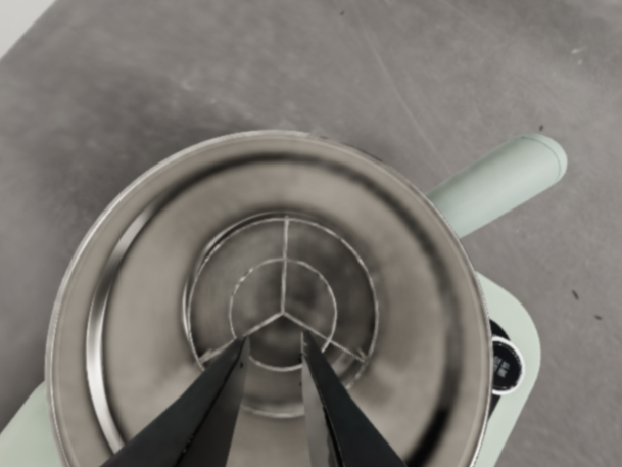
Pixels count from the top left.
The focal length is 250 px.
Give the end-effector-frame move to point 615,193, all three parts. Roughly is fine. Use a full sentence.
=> In gripper coordinates, the offset from the fingertips to point 615,193 is 32cm right, 4cm up and 16cm forward.
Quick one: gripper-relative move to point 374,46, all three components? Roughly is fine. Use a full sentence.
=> Relative to the jaws and in their own frame, point 374,46 is 10cm right, 19cm up and 23cm forward.
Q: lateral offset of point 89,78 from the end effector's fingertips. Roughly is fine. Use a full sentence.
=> The lateral offset of point 89,78 from the gripper fingertips is 21cm left.
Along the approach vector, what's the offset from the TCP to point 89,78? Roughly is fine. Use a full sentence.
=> Only counting the approach direction, point 89,78 is forward of the fingertip plane by 22cm.
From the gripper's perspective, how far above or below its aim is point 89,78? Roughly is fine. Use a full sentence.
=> For the arm to point straight at point 89,78, its up/down shift in the gripper's own frame is 15cm up.
